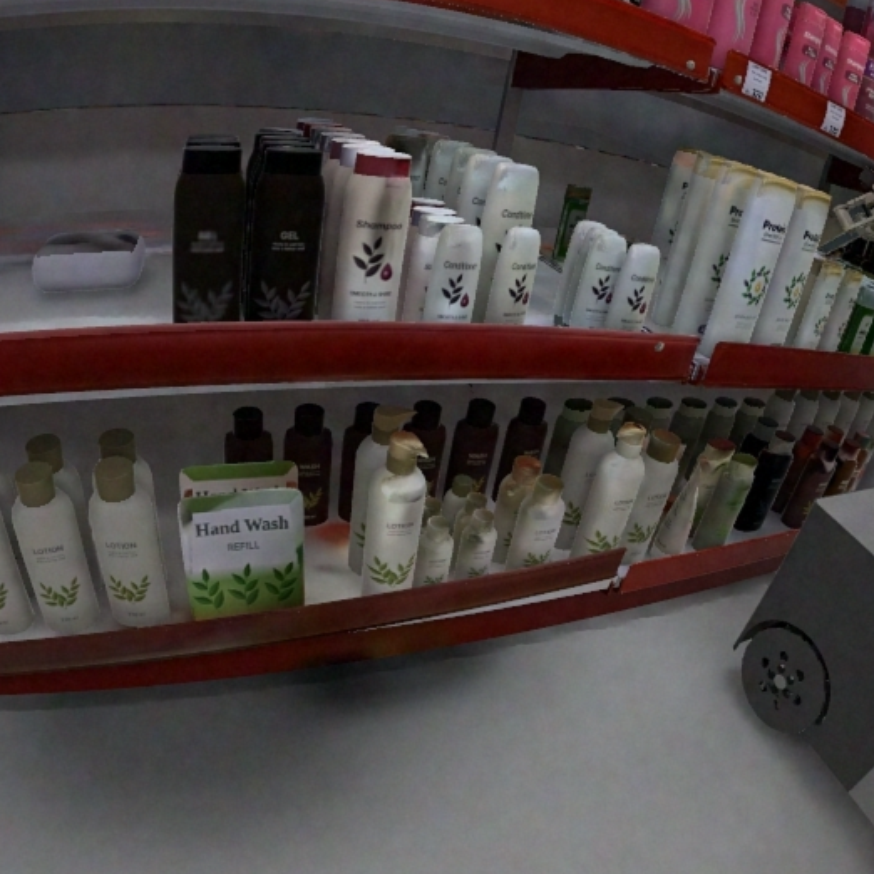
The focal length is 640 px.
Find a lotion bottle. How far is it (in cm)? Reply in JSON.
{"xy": [387, 556], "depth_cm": 64.0}
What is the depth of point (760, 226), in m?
0.593
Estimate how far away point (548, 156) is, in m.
1.072
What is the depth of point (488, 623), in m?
0.792
